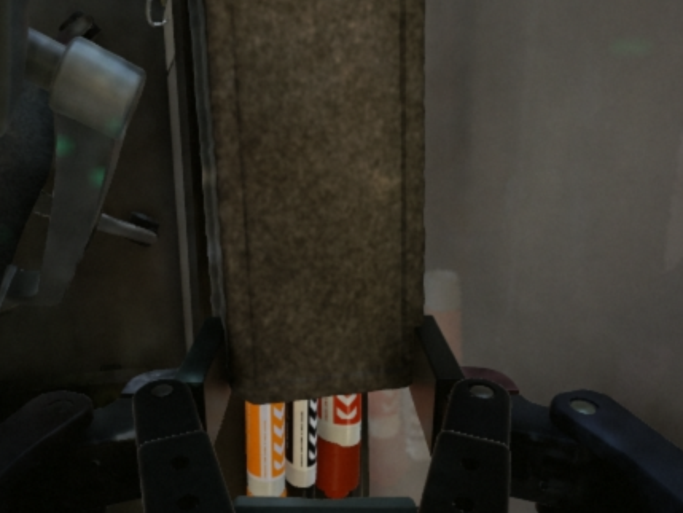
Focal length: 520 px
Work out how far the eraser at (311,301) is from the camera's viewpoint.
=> 138 mm
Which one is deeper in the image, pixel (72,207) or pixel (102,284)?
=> pixel (102,284)
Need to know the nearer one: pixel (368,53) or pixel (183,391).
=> pixel (183,391)
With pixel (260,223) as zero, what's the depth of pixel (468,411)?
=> -29 mm
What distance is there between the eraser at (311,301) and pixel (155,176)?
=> 999 mm
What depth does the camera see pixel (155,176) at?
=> 1047 mm
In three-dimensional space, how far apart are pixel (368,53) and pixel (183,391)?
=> 91 mm
